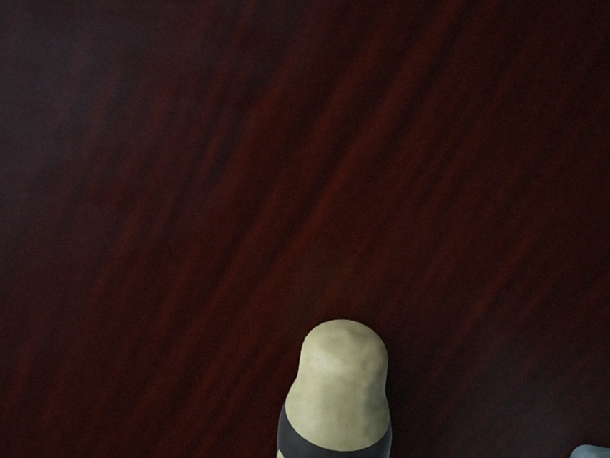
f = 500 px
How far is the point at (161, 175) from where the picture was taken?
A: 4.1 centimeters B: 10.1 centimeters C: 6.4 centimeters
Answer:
B
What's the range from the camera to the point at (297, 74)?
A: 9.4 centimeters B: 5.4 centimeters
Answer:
A
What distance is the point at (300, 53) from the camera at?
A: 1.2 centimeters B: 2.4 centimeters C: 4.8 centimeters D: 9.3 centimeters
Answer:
D
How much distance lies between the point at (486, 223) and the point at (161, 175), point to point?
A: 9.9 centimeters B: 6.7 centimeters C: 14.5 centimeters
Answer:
B
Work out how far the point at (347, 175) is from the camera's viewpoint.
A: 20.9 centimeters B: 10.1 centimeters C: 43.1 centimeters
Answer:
B
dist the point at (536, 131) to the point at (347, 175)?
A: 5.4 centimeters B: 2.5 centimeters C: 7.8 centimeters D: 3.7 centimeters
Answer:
D
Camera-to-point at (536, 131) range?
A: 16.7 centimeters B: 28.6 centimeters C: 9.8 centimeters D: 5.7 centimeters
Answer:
C
